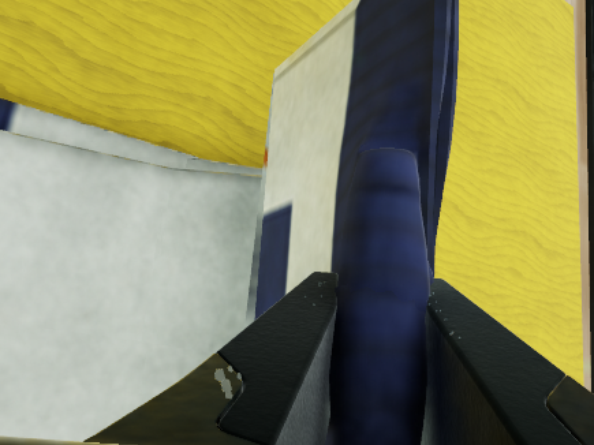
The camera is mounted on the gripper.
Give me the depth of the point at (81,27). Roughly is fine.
about 22 cm
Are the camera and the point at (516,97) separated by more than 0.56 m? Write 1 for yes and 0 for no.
0
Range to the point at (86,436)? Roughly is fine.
about 20 cm
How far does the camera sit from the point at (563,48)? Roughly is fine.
about 41 cm
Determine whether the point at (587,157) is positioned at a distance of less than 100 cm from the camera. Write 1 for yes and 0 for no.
1
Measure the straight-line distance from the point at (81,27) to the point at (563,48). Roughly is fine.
about 30 cm
